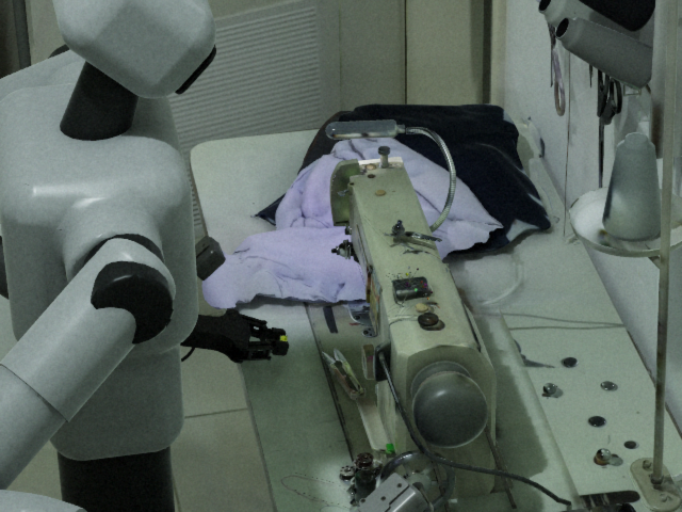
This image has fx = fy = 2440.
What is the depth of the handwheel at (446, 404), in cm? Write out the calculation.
True span ≈ 10.1 cm
Edge pixels: (427, 365), (466, 444)
Span in pixels = √((466 − 427)² + (444 − 365)²) = 88 px
Depth = focal length × true span / span in pixels = 2440 × 10.1 / 88 = 280.0 cm
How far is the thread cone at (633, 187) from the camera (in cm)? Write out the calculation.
True span ≈ 12.8 cm
Edge pixels: (630, 241), (637, 132)
Span in pixels = √((637 − 630)² + (241 − 132)²) = 109 px
Depth = focal length × true span / span in pixels = 2440 × 12.8 / 109 = 286.5 cm
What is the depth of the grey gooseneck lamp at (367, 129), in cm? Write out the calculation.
True span ≈ 10.1 cm
Edge pixels: (326, 131), (404, 128)
Span in pixels = √((404 − 326)² + (131 − 128)²) = 78 px
Depth = focal length × true span / span in pixels = 2440 × 10.1 / 78 = 315.9 cm
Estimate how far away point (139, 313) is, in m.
2.39
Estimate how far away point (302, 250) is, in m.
3.30
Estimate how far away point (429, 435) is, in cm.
276.9
